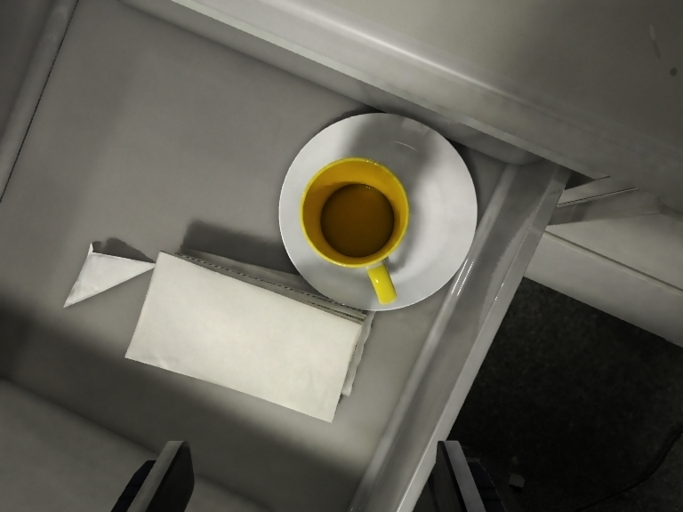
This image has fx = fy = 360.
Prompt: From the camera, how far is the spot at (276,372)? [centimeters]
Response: 32.9

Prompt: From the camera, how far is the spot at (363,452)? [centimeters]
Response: 37.3

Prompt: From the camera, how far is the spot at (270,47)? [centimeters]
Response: 33.1

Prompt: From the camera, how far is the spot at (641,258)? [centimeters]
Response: 33.2

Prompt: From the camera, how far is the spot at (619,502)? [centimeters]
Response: 103.9

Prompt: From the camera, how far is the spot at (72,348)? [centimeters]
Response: 39.4

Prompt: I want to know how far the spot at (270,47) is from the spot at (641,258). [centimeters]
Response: 38.9

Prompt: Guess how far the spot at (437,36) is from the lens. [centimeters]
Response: 17.1

